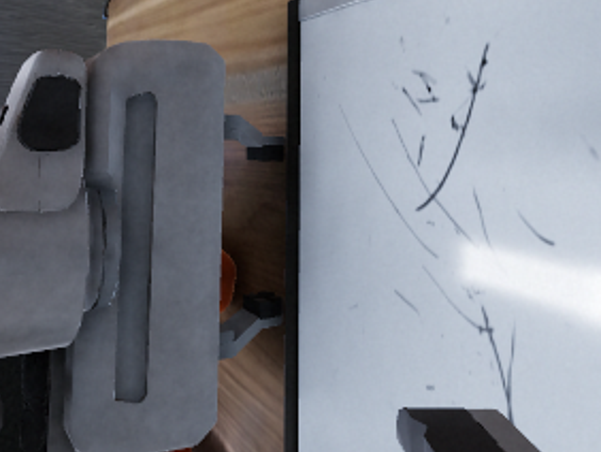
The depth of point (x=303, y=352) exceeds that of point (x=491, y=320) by 3.4 inches.
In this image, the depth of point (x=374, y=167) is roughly 9.0 inches.
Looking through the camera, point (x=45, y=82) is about 6.8 inches away.
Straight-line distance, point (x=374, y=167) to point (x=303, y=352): 4.4 inches.
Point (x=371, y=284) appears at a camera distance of 9.5 inches.
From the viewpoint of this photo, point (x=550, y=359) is 7.2 inches away.
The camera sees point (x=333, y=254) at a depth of 10.1 inches.
